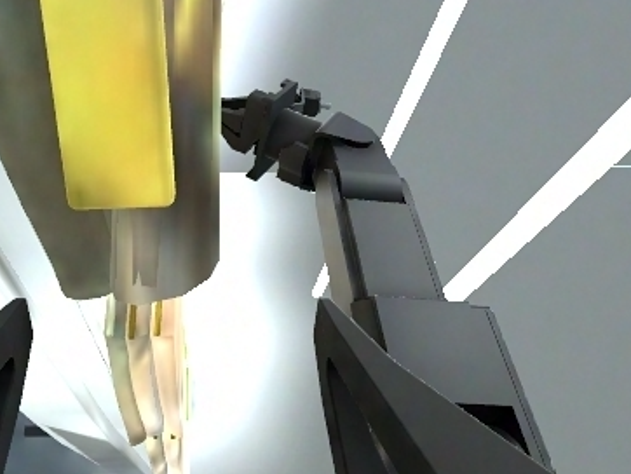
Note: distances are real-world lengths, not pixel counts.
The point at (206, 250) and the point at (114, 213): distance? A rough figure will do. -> The distance is about 1 inch.
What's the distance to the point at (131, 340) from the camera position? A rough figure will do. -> 27 inches or so.
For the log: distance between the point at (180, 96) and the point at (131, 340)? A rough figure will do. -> I'd say 24 inches.
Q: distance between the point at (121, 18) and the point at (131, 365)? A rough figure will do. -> 28 inches or so.
